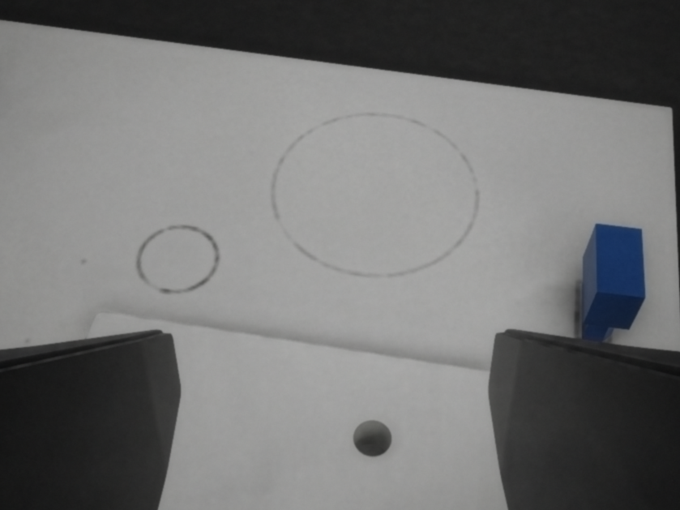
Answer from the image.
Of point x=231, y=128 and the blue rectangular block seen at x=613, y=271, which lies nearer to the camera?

The blue rectangular block seen at x=613, y=271, by the look of it.

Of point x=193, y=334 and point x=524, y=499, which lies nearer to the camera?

Point x=524, y=499, by the look of it.

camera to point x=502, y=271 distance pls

Somewhere near 10.6 in.

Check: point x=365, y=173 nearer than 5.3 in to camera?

no

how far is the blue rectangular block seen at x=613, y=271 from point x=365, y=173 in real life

Somewhere around 3.3 in.

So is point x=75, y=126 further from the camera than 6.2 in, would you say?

yes

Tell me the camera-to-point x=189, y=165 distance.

Roughly 11.4 in from the viewpoint.

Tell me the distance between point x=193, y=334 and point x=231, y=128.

I get 3.3 in.

